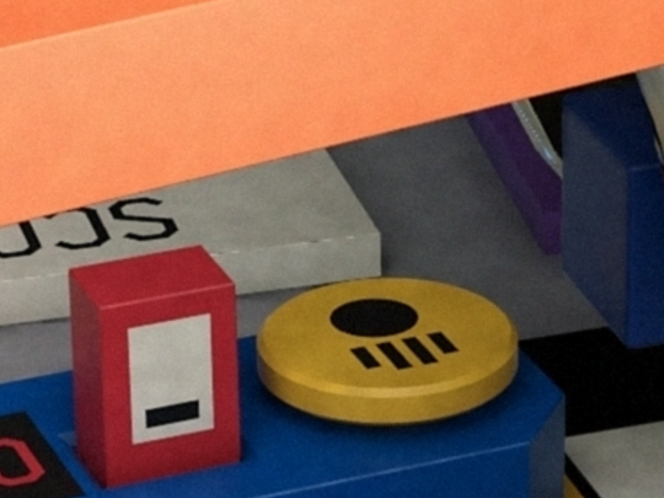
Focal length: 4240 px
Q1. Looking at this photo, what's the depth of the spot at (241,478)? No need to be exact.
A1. approximately 60 centimeters

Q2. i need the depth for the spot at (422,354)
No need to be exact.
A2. approximately 61 centimeters

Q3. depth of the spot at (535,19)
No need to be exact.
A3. approximately 44 centimeters

